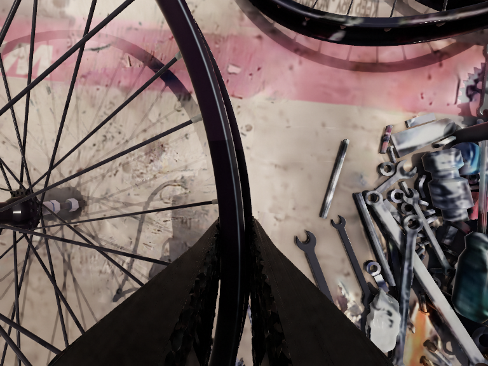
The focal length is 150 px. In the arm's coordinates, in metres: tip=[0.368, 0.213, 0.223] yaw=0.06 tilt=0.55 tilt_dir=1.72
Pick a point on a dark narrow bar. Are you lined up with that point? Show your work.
Dark narrow bar: pixel (391, 248)
Spot straight below the gripper: (243, 203)
Gap right in the picture ≈ 0.217 m
Gap up in the picture ≈ -0.057 m
Picture right, in the arm's axes = (cos(yaw), sin(yaw)) = (cos(0.06), sin(0.06)) = (0.998, 0.060)
Picture up, in the arm's axes = (-sin(yaw), cos(yaw)) = (-0.060, 0.998)
Move = gap right * picture right + gap up * picture up = 0.217 * (0.998, 0.060) + (-0.057) * (-0.060, 0.998) = (0.220, -0.044) m
New position = tip + move = (0.368, 0.213) + (0.220, -0.044) = (0.588, 0.169) m
Distance to move = sqrt(0.220^2 + (-0.044)^2) = 0.224 m
Lined up (within 0.02 m)? 0.224 >= 0.02, so no
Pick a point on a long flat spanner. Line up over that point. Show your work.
Long flat spanner: pixel (443, 311)
Spot straight below the gripper: (243, 203)
Gap right in the picture ≈ 0.270 m
Gap up in the picture ≈ -0.130 m
Picture right, in the arm's axes = (cos(yaw), sin(yaw)) = (cos(0.06), sin(0.06)) = (0.998, 0.060)
Picture up, in the arm's axes = (-sin(yaw), cos(yaw)) = (-0.060, 0.998)
Move = gap right * picture right + gap up * picture up = 0.270 * (0.998, 0.060) + (-0.130) * (-0.060, 0.998) = (0.277, -0.114) m
New position = tip + move = (0.368, 0.213) + (0.277, -0.114) = (0.645, 0.099) m
Distance to move = sqrt(0.277^2 + (-0.114)^2) = 0.300 m
Lined up before the move (within 0.02 m)? 0.300 >= 0.02, so no
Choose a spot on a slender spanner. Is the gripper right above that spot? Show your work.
Slender spanner: pixel (413, 201)
Spot straight below the gripper: (243, 203)
Gap right in the picture ≈ 0.240 m
Gap up in the picture ≈ 0.013 m
Picture right, in the arm's axes = (cos(yaw), sin(yaw)) = (cos(0.06), sin(0.06)) = (0.998, 0.060)
Picture up, in the arm's axes = (-sin(yaw), cos(yaw)) = (-0.060, 0.998)
Move = gap right * picture right + gap up * picture up = 0.240 * (0.998, 0.060) + 0.013 * (-0.060, 0.998) = (0.239, 0.027) m
New position = tip + move = (0.368, 0.213) + (0.239, 0.027) = (0.607, 0.240) m
Distance to move = sqrt(0.239^2 + 0.027^2) = 0.241 m
Lined up (within 0.02 m)? 0.241 >= 0.02, so no
